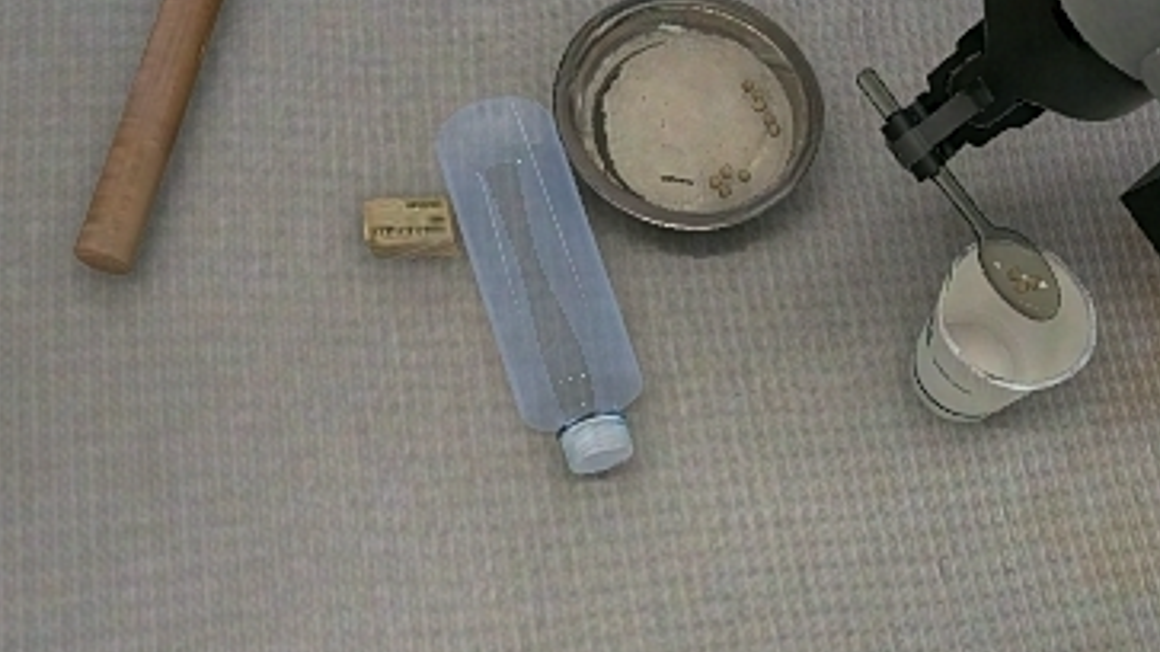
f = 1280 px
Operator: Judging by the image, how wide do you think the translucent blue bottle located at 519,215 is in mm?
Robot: 57
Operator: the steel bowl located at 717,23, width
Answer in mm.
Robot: 132
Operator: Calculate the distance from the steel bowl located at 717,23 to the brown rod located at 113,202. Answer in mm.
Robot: 303
